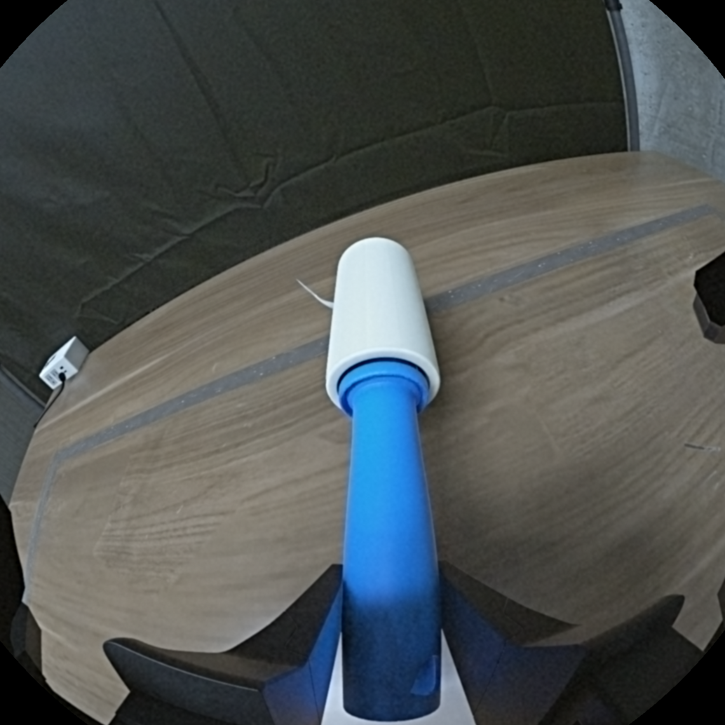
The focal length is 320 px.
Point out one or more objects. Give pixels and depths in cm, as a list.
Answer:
- lint roller [383, 656]: 5.7 cm
- white power supply box [58, 363]: 42.2 cm
- white cylinder [368, 284]: 14.8 cm

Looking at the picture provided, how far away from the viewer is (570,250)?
23.7 centimetres

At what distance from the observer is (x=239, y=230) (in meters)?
0.432

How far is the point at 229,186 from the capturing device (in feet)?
1.250

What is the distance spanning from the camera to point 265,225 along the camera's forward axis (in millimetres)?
438

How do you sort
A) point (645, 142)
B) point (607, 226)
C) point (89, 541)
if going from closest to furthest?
1. point (89, 541)
2. point (607, 226)
3. point (645, 142)

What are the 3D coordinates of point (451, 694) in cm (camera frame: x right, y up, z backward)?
(4.0, -14.6, -8.0)

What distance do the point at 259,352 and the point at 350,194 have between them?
30.1cm

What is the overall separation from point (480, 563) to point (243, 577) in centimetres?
13.0

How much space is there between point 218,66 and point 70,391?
1.950 feet

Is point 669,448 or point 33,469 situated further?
point 33,469

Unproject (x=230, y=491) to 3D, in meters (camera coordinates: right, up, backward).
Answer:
(-0.088, -0.087, -0.188)

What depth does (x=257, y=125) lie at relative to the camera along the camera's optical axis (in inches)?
13.02

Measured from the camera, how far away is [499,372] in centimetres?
18.6

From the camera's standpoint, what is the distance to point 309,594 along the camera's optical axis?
69 mm

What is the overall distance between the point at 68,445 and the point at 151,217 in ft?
1.184

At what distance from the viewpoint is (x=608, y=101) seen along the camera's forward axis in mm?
337

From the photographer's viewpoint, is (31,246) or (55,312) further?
(55,312)
